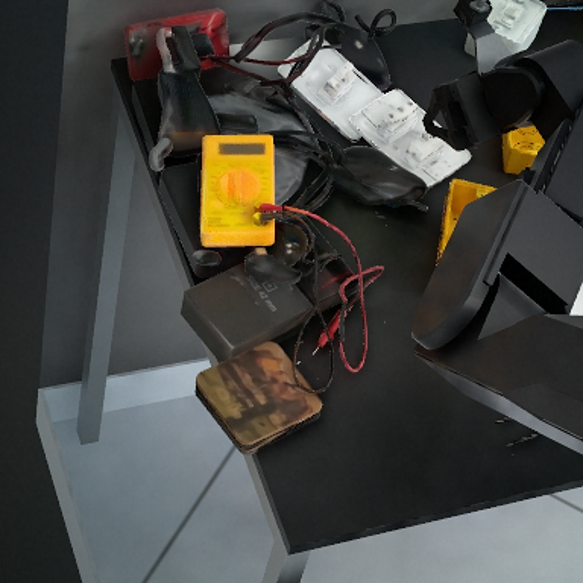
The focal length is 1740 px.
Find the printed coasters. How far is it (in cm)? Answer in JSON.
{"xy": [255, 381], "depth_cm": 163.0}
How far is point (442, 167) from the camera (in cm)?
185.7
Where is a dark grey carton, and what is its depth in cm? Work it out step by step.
Location: (240, 310)
Opposite edges: (196, 333), (295, 285)
Apparent size = √((295 − 196)² + (333 − 285)²) = 110 px
Actual size ≈ 10.7 cm
Distance = focal length × actual size / apparent size = 1740 × 10.7 / 110 = 169.3 cm
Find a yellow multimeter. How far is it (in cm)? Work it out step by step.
Location: (239, 164)
Opposite edges: (202, 191), (274, 191)
Apparent size = 274 − 202 = 72 px
Actual size ≈ 7.0 cm
Distance = focal length × actual size / apparent size = 1740 × 7.0 / 72 = 169.2 cm
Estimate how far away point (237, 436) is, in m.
1.589
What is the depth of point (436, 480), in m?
1.622
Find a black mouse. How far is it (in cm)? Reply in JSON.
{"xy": [380, 178], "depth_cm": 179.4}
